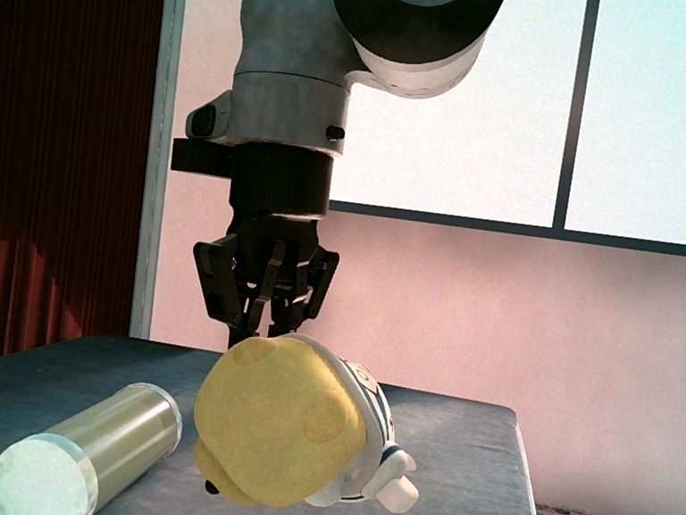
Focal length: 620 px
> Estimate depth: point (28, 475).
I'd say 16.8 inches.
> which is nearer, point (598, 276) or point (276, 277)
That's point (276, 277).
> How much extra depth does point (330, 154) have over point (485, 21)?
It's 4.7 inches deeper.
